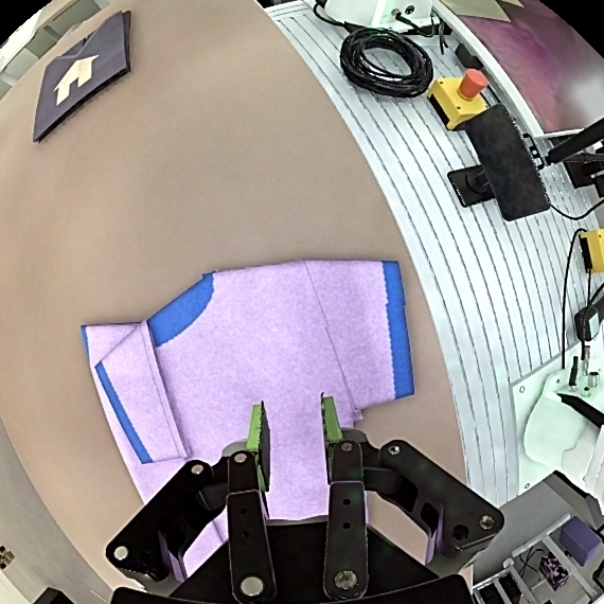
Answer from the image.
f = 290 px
[request] Would the gripper still be short of the phone seen at (520, 180) after advancing 300 mm in the direction it points?
[reply] Nope
[request] How deep is the folded shirt seen at (112, 68) relative to the fingertips, in the gripper's pointing direction?
[reply] 171 mm
[request] If I'm the end effector, what's the offset to point (444, 277) from my fingertips?
[reply] Right by 210 mm / up by 44 mm / forward by 214 mm
[request] How much should the hand move up or down, in its own frame, to line up with point (388, 348)?
[reply] Up by 10 mm
[request] How far are the tips of the gripper jaws from point (445, 172)?
[reply] 393 mm
[request] Is the phone stand seen at (473, 178) less than 900 mm away from the gripper tips or not?
[reply] Yep
[request] Say the move that gets the fingers lined up with the phone seen at (520, 180).
[reply] Right by 279 mm / up by 186 mm
[request] side-to-side offset of the folded shirt seen at (112, 68) from fingertips
[reply] Left by 215 mm
